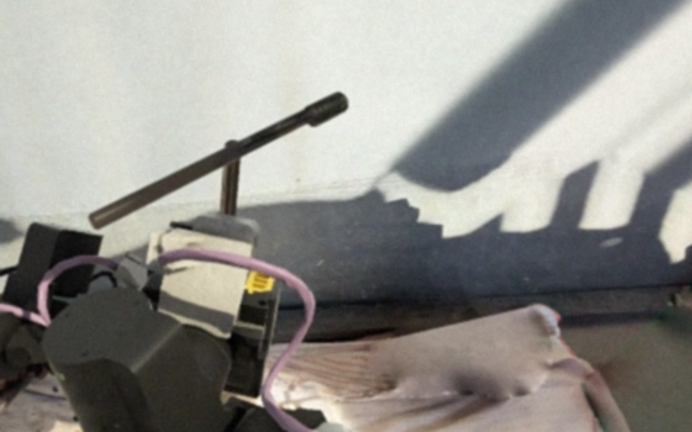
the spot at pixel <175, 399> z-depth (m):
0.315
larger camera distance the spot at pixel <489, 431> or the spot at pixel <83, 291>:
spot at pixel <489, 431>
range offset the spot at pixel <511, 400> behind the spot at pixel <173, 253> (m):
0.429
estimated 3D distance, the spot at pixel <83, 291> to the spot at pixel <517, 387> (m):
0.516
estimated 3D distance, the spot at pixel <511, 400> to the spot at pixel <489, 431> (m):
0.051
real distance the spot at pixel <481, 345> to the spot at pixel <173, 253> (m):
0.580
